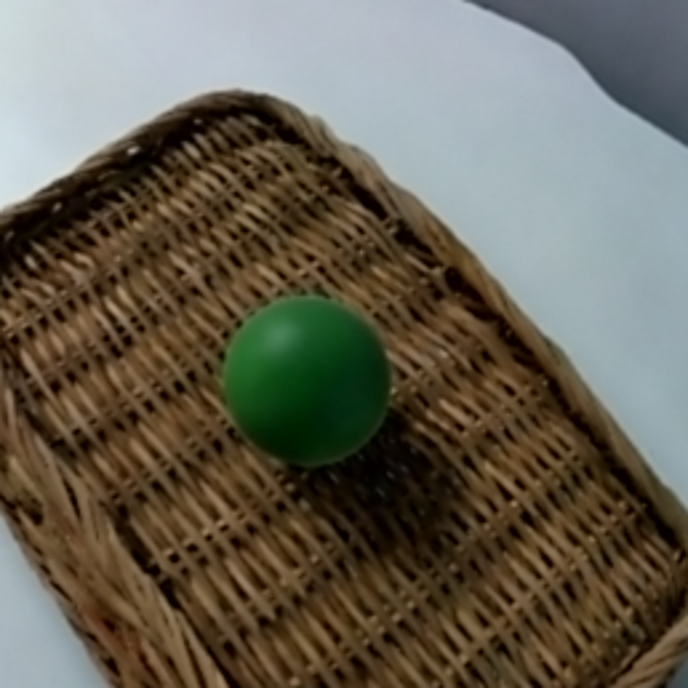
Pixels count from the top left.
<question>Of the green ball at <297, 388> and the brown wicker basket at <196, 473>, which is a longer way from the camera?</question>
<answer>The brown wicker basket.</answer>
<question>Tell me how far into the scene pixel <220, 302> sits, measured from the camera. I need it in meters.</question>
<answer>Approximately 0.22 m.</answer>
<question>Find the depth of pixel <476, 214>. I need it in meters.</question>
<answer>Approximately 0.33 m.</answer>
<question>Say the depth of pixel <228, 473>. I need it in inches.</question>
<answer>Approximately 8 in.</answer>
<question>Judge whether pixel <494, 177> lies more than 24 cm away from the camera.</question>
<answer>Yes.</answer>
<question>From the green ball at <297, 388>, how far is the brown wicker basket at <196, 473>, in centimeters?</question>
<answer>Approximately 5 cm.</answer>
